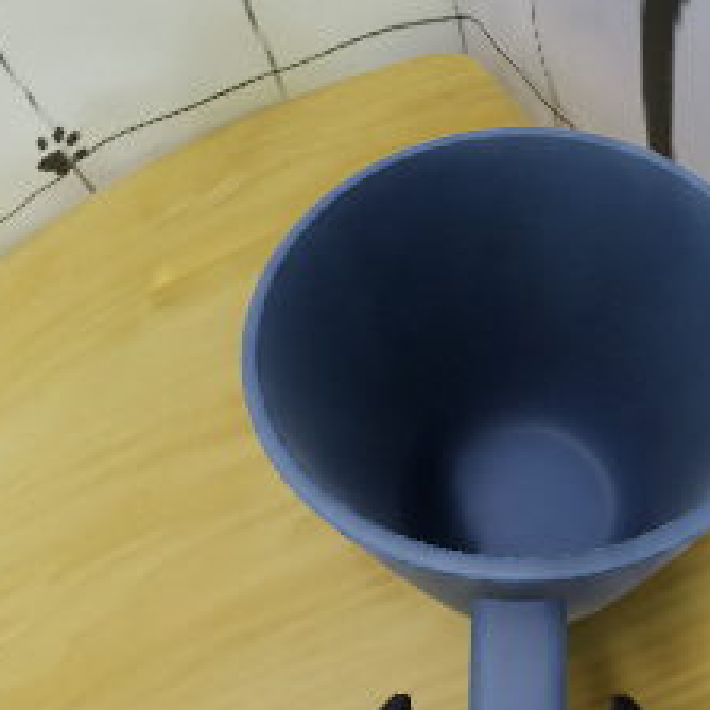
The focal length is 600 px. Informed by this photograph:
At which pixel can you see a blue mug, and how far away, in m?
(593, 421), 0.167 m

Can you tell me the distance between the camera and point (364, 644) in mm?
159

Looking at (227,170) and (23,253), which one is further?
(23,253)

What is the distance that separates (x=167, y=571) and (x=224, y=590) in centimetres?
2.5

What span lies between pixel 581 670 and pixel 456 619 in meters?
0.04

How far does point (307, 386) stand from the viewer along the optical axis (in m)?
0.11

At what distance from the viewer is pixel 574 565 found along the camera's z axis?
0.06m

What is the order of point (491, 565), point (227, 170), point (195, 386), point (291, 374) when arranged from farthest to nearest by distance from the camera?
point (227, 170) > point (195, 386) > point (291, 374) > point (491, 565)

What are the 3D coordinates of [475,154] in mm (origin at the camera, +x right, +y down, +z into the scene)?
(21, -41, 115)

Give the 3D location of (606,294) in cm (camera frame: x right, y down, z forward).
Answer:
(5.7, -1.6, 13.3)

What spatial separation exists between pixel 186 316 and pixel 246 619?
0.13m

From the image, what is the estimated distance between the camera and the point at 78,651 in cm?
18.5

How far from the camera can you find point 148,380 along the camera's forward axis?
0.790 feet

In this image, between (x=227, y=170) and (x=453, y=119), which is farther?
(x=227, y=170)

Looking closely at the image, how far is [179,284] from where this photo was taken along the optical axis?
0.878 feet

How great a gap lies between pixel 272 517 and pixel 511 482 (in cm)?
7.8

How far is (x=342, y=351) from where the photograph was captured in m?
0.13

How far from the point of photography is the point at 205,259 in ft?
0.89
